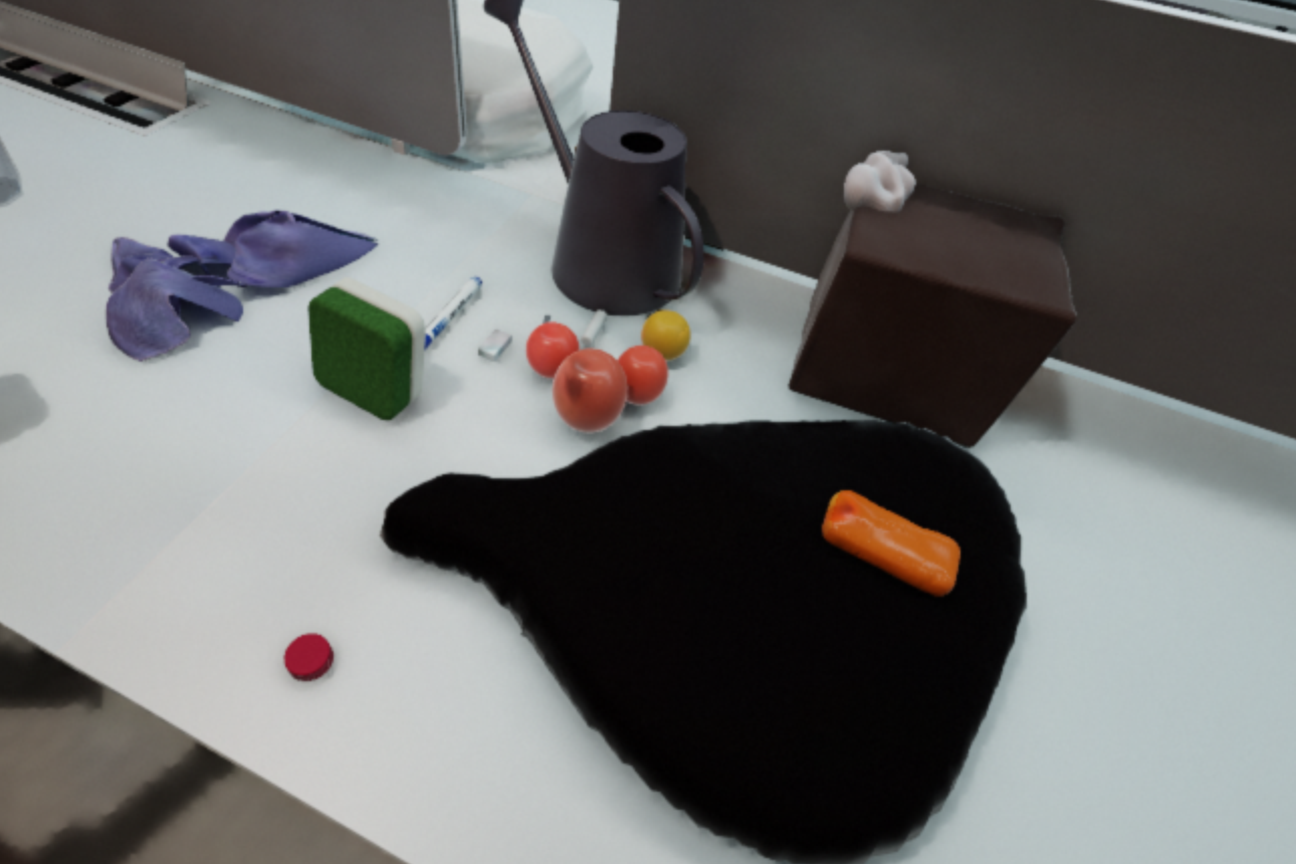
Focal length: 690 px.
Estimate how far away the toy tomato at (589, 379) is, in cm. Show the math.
Real size ≈ 7.6 cm
Opposite edges: (589, 347), (589, 431)
Apparent size = 431 − 347 = 84 px
Depth = focal length × real size ÷ apparent size = 690 × 7.6 ÷ 84 = 62.4 cm
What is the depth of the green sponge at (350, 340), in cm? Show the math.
Real size ≈ 11.1 cm
Opposite edges: (309, 320), (423, 377)
Apparent size = √((423 − 309)² + (377 − 320)²) = 127 px
Depth = focal length × real size ÷ apparent size = 690 × 11.1 ÷ 127 = 60.3 cm
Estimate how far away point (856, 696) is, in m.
0.440
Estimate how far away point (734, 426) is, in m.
0.601
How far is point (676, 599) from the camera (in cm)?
47.4
